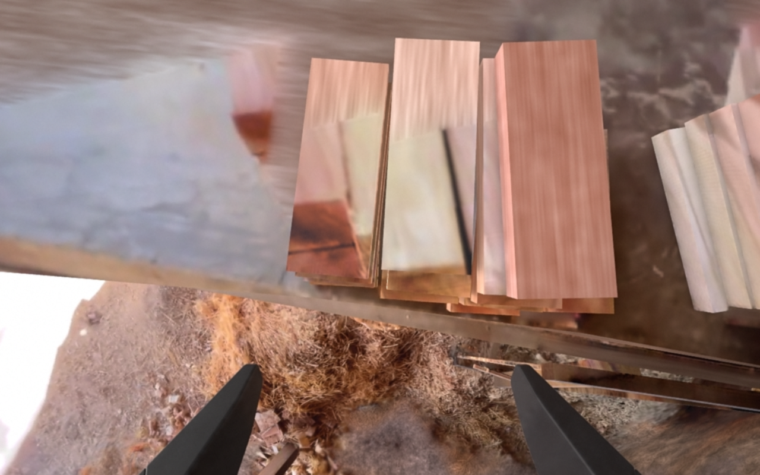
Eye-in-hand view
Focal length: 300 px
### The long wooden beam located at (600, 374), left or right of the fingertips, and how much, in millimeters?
Maybe 237 mm to the right.

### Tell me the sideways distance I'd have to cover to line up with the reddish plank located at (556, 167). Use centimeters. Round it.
For the reddish plank located at (556, 167): 13 cm to the right.

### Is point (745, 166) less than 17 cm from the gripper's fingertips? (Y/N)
N

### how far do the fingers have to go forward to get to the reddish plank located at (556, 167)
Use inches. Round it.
Still 6 in.

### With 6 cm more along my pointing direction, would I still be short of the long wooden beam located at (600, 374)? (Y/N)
Y

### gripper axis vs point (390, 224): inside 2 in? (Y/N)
Y

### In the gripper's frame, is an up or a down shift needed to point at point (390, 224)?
For pointing at point (390, 224), the required vertical shift in the gripper's own frame is down.

